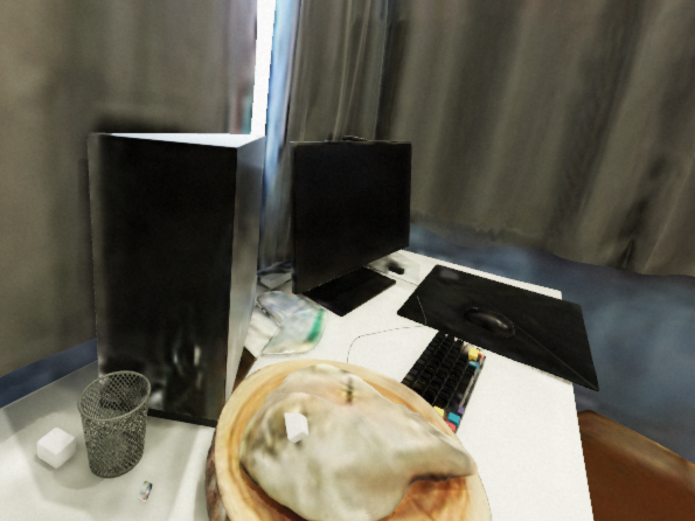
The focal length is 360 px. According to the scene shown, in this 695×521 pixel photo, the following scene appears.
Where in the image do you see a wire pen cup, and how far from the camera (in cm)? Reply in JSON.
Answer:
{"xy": [120, 465], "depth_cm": 46.3}

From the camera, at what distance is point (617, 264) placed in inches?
50.26

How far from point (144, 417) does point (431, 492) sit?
0.363 m

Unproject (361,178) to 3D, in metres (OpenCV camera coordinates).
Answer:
(0.018, -0.240, 0.958)

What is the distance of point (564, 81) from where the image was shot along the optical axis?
116.3cm

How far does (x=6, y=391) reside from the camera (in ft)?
1.664

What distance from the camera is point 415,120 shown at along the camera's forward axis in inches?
51.86

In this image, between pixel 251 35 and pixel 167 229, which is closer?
pixel 167 229

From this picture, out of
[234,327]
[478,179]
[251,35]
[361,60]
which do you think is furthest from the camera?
[478,179]

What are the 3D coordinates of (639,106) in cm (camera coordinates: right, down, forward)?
(76.5, -44.9, 109.4)

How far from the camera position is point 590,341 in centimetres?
146.4

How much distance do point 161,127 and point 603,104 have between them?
3.913 ft

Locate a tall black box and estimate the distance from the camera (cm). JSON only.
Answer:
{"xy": [200, 286], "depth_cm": 47.6}

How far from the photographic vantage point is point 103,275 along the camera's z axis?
460 millimetres

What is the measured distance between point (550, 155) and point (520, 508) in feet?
3.383

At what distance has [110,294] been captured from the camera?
473mm

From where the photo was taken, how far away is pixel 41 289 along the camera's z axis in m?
0.402

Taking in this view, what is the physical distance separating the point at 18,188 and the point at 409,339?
79.6 centimetres

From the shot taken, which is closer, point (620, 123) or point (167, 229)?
point (167, 229)
